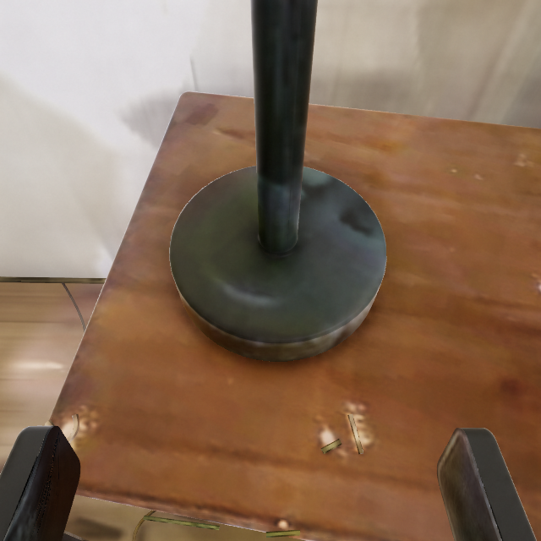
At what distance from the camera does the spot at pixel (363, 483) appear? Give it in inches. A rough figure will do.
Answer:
~10 inches
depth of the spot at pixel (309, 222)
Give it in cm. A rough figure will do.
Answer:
~31 centimetres
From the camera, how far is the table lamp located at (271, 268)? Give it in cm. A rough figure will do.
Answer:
~29 centimetres
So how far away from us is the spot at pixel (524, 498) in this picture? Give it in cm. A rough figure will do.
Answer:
~25 centimetres
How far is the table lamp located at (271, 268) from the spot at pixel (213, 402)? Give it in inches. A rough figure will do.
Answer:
~4 inches
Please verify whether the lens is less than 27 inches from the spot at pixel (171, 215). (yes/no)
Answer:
yes
